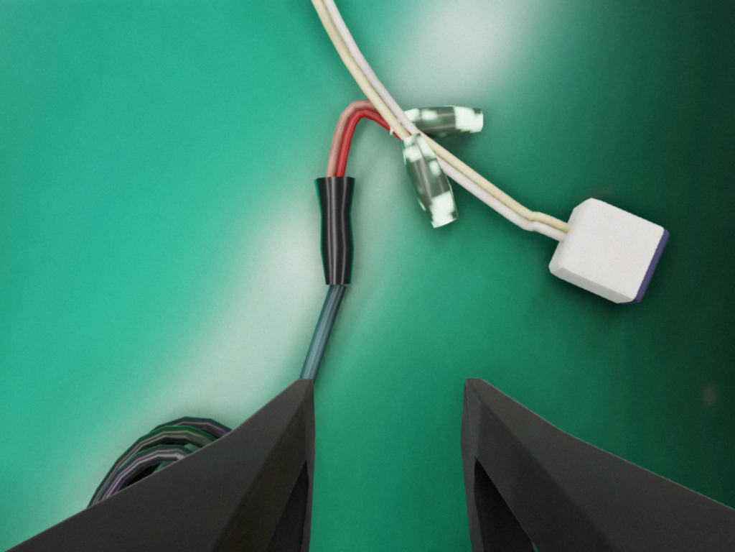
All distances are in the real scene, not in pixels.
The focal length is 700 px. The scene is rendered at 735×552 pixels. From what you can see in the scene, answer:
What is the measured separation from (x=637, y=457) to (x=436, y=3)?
0.400ft

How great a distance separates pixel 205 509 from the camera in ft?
0.20

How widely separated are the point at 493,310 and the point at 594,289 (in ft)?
0.08

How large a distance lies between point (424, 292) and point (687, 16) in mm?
96

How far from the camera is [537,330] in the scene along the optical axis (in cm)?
17.1

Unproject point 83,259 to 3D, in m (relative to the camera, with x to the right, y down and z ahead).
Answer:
(-0.069, -0.004, 0.172)

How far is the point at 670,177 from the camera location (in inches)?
6.84

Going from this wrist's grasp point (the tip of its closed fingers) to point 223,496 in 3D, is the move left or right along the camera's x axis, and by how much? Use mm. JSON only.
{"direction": "left", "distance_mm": 17}

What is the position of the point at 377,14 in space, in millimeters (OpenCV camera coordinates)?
(3, -66, 177)

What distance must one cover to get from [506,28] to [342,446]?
111 mm

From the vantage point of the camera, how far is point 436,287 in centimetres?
17.2

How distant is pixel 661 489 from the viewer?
6.7 cm

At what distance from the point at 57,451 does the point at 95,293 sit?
3.9 centimetres

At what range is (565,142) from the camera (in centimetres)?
17.4

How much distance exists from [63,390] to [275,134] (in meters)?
0.08

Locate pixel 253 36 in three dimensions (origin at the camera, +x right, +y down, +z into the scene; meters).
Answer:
(-0.029, -0.060, 0.177)

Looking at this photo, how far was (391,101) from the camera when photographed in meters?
0.16

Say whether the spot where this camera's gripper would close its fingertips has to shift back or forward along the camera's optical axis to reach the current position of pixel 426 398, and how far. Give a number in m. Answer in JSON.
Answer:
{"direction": "forward", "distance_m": 0.048}

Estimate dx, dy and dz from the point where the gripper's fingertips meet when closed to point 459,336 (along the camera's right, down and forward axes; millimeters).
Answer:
(19, -9, 49)

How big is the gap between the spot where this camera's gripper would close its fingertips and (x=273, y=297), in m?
0.06

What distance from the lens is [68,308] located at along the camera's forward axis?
0.17m

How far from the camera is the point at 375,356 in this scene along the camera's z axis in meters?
0.17
